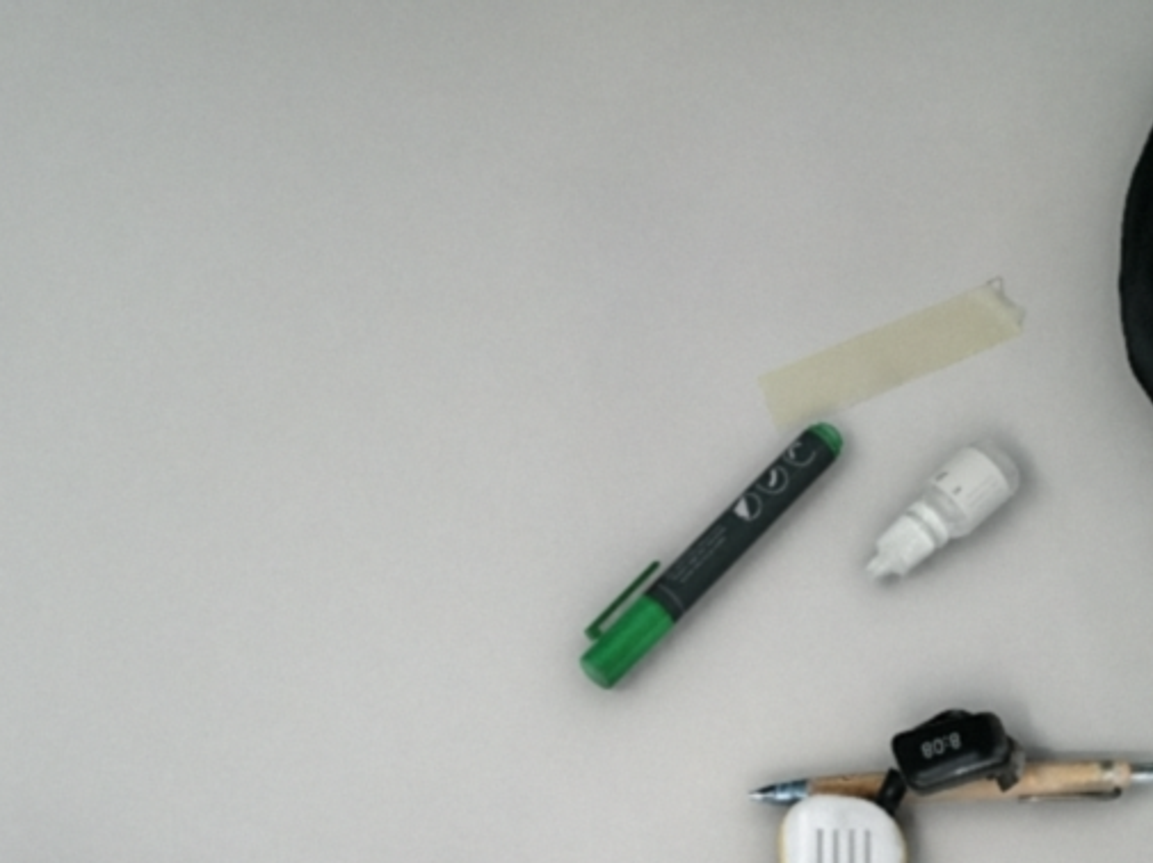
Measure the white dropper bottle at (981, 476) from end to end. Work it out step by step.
True size ≈ 3.2 cm
Opposite edges: (937, 515), (1006, 455)
Size in the image = √((1006 − 937)² + (515 − 455)²) = 91 px
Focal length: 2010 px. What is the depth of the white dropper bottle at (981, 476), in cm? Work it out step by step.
Depth = focal length × true size ÷ size in the image = 2010 × 3.2 ÷ 91 = 70.7 cm
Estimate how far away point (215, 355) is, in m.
0.771
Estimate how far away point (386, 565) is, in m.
0.721
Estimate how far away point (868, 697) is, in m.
0.683
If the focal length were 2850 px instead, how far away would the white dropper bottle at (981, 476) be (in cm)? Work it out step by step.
Depth = focal length × true size ÷ size in the image = 2850 × 3.2 ÷ 91 = 100.2 cm
